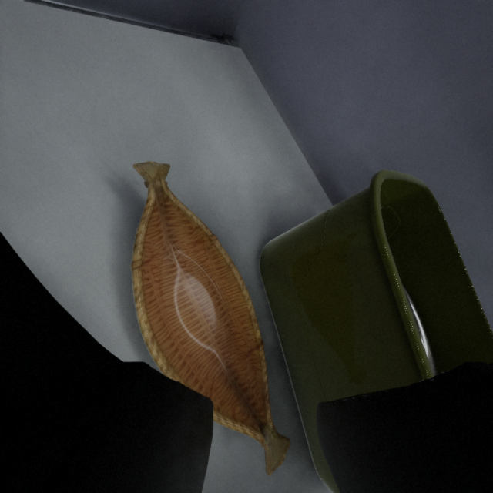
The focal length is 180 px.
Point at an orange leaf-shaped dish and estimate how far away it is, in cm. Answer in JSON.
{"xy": [207, 356], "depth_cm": 18.8}
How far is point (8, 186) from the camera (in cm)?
14.5
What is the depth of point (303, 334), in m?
0.197
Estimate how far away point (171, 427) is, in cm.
3.2
